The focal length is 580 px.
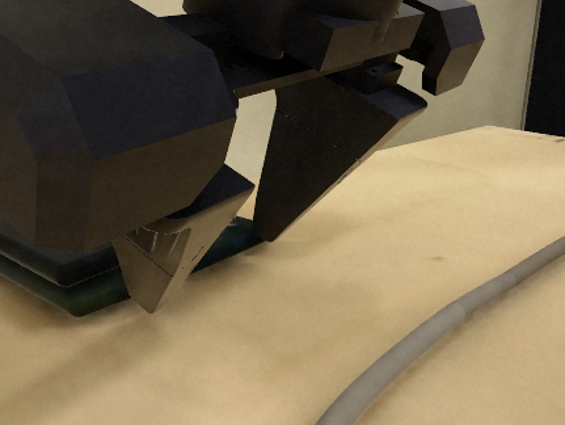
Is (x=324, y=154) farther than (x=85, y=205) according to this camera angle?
Yes

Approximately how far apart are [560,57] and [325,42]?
1051 mm

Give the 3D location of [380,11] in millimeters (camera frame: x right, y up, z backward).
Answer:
(23, 48, -140)

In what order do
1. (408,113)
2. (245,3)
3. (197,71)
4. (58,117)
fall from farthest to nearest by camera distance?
(408,113) → (245,3) → (197,71) → (58,117)

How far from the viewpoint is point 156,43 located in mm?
103

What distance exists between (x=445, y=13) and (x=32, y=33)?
142mm

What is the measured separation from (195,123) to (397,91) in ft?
0.419

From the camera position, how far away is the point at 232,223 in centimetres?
25.3

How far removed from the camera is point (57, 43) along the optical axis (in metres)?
0.092

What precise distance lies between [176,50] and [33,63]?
0.026 metres

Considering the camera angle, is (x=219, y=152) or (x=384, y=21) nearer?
(x=219, y=152)

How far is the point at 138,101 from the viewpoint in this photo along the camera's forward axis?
0.306 feet

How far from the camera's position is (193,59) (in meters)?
0.104

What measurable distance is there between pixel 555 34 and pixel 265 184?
988mm

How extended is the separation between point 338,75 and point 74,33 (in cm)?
12.1

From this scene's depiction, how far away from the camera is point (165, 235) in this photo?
0.472 ft

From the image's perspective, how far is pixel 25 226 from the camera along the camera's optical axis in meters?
0.093

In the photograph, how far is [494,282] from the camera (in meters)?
0.201

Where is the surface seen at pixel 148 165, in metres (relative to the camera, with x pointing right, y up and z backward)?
(-0.022, 0.008, -0.096)

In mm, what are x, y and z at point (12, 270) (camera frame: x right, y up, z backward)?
(-101, -22, -211)

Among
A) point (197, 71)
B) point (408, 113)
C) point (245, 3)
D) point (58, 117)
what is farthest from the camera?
point (408, 113)

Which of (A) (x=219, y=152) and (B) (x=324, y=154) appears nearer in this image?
(A) (x=219, y=152)

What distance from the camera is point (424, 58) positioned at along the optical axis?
0.761ft
